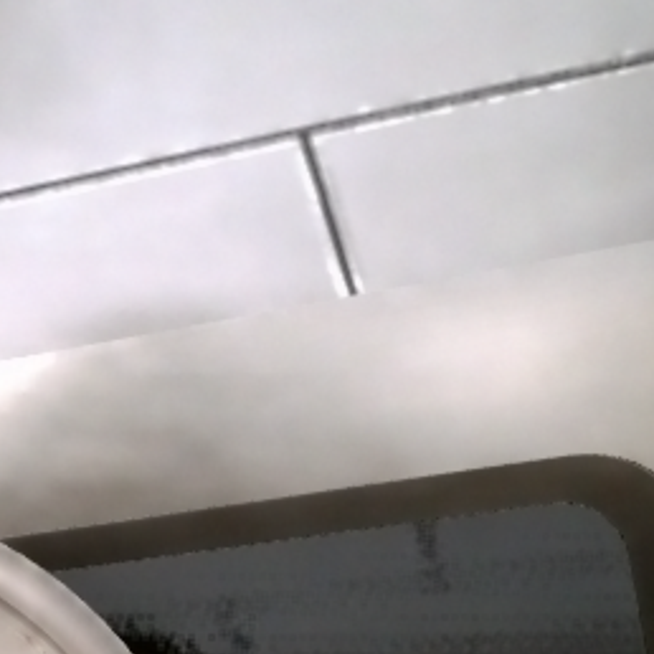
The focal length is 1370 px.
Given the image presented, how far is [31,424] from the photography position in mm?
214

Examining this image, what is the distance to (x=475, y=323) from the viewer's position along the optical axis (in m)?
0.207

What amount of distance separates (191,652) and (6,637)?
0.037 metres

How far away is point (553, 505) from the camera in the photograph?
0.183 m

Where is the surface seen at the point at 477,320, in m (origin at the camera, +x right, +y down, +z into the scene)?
(0.022, -0.001, 0.207)

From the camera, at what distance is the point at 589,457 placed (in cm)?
18.6

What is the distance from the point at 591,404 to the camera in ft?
0.639

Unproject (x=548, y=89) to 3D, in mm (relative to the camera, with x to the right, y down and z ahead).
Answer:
(28, -30, 184)

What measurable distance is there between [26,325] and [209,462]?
3.9cm

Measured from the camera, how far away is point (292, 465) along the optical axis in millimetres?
199

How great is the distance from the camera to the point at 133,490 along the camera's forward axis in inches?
7.97

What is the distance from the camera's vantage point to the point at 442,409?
19.9 cm

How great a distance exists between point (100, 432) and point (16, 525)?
0.064 ft

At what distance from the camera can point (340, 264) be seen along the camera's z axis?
0.686ft

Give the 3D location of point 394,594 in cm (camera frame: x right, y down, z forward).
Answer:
(0.9, 3.5, 18.0)

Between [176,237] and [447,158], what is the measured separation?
1.60 inches
